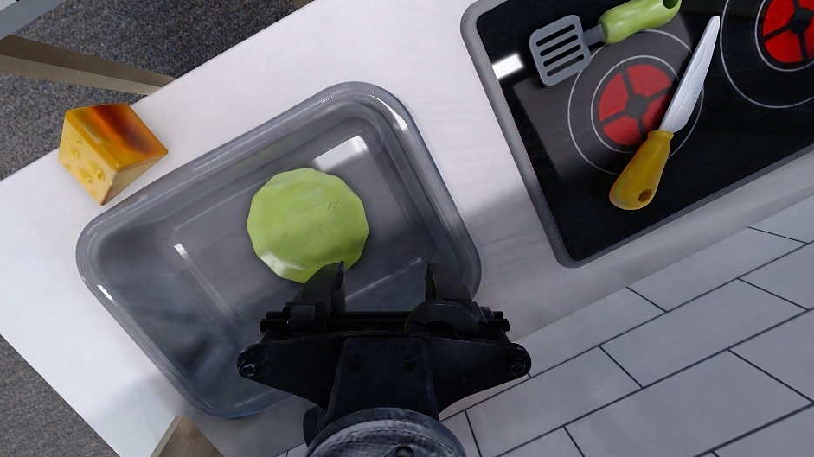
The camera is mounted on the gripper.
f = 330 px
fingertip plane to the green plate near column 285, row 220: 10.9 centimeters
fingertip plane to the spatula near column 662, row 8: 4.2 centimeters
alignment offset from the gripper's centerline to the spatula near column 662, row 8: right by 15.5 centimeters and up by 14.6 centimeters
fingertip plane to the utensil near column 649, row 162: 4.8 centimeters
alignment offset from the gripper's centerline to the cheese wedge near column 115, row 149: left by 14.4 centimeters and up by 6.9 centimeters
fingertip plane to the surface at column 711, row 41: 6.2 centimeters
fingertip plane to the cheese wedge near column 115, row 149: 1.7 centimeters
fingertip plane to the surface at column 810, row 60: 7.1 centimeters
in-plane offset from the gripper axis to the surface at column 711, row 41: right by 20.3 centimeters and up by 13.4 centimeters
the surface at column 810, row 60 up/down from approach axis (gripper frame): up by 12.5 centimeters
